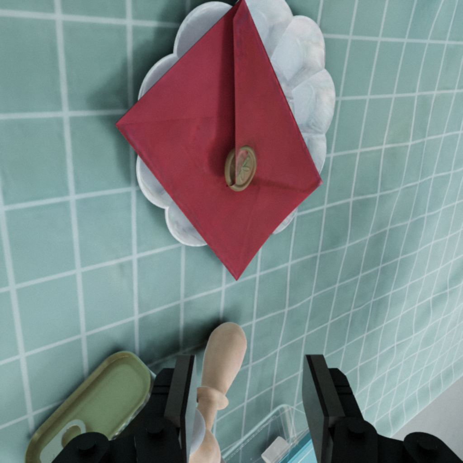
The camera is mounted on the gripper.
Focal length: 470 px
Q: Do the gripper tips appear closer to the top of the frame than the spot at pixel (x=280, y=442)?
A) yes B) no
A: A) yes
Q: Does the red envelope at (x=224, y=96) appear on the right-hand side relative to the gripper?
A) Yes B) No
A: B) No
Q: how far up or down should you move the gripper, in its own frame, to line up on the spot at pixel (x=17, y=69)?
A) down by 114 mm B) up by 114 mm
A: B) up by 114 mm
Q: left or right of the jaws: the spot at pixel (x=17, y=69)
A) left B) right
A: A) left
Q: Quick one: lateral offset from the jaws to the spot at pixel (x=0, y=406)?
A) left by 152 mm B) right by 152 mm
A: A) left by 152 mm
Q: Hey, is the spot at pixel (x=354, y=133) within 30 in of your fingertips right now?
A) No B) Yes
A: B) Yes
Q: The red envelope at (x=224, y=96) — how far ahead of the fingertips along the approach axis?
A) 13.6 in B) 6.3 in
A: B) 6.3 in
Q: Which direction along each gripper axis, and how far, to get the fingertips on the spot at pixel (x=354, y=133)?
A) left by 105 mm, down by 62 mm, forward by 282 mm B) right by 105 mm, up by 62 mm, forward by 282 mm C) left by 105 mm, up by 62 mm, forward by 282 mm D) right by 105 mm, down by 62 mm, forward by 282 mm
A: B) right by 105 mm, up by 62 mm, forward by 282 mm
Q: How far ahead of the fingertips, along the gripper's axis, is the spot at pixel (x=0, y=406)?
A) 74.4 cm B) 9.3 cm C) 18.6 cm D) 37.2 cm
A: B) 9.3 cm
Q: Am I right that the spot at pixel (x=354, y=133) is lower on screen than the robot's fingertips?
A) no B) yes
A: A) no
